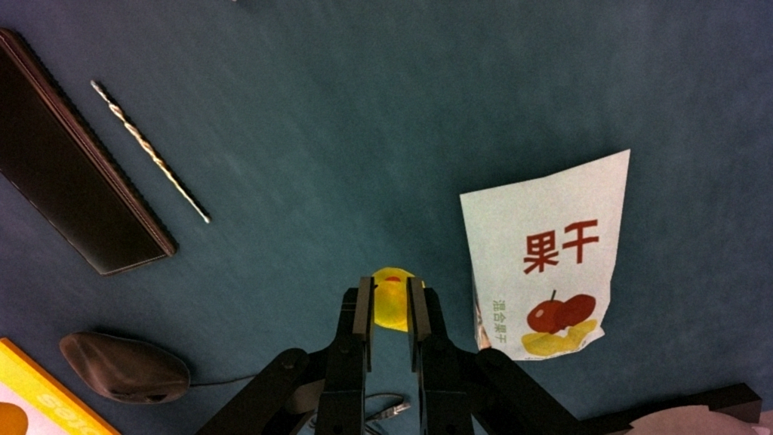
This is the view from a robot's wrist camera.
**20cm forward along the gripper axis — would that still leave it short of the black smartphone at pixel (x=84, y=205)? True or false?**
False.

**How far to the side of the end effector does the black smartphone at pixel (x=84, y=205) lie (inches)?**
It's 8.7in to the left.

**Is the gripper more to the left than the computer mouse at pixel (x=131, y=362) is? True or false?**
False.

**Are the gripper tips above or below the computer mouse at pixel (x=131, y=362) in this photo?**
In the photo, the gripper tips are above the computer mouse at pixel (x=131, y=362).

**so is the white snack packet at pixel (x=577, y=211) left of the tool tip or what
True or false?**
False.

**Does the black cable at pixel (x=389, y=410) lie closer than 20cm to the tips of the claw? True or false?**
False.

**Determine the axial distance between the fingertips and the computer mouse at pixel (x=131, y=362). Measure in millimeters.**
About 77mm along the axis.

